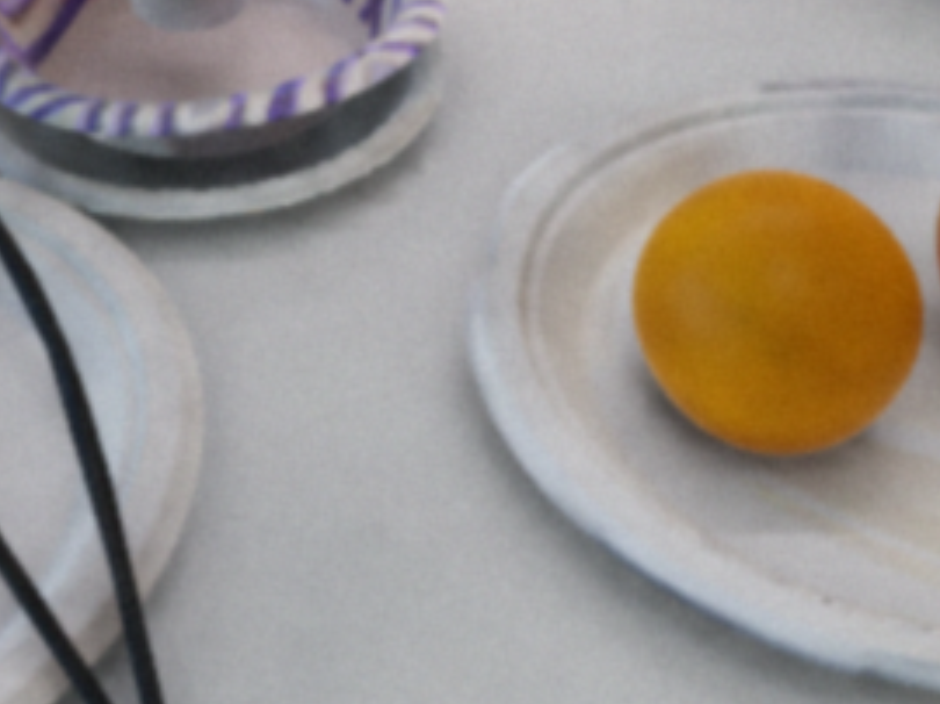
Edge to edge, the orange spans 0.07 meters.
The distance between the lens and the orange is 0.36 meters.
